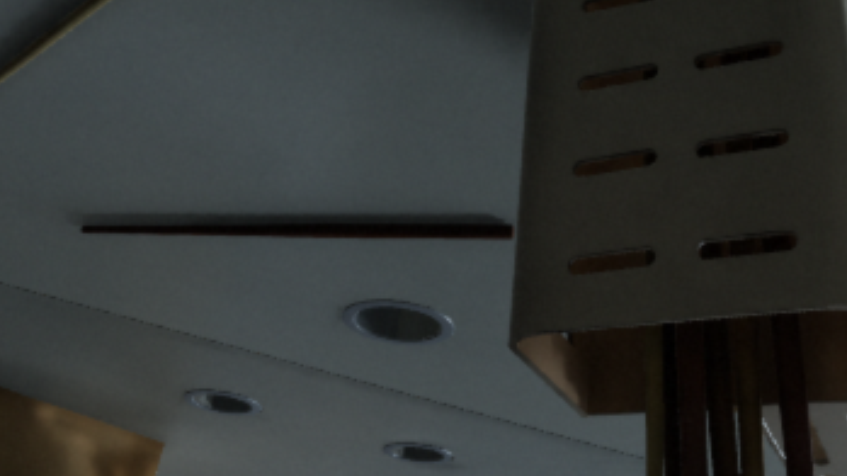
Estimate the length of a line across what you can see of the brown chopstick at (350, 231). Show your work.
Actual size: about 24.8 cm
Edge pixels: (82, 231), (513, 231)
Size in the image = 513 - 82 = 431 px
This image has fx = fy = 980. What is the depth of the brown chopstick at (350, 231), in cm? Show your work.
Distance = focal length * actual size / size in the image = 980 * 24.8 / 431 = 56.4 cm
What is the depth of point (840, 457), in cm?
26.0
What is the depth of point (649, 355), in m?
0.23
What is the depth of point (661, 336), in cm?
23.2
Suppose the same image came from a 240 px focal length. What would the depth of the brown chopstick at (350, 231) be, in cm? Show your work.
Distance = focal length * actual size / size in the image = 240 * 24.8 / 431 = 13.8 cm
